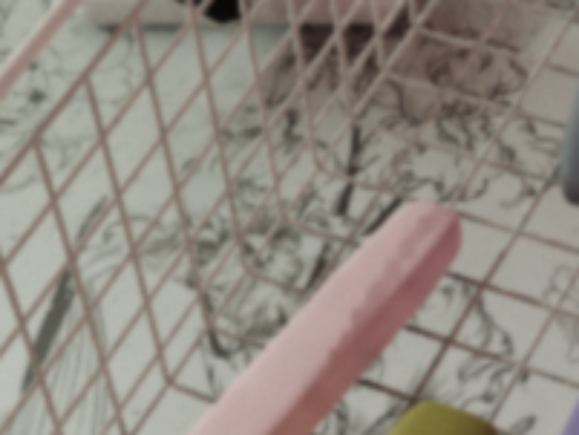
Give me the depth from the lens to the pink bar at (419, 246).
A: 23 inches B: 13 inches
B
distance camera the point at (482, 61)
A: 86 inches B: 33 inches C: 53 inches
B
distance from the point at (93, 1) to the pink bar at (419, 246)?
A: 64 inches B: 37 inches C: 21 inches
C
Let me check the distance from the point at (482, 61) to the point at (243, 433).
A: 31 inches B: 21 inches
B
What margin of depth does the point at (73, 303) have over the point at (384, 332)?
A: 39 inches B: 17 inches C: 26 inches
B
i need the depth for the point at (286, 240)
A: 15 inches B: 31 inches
B
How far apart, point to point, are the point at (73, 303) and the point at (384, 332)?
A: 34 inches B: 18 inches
B
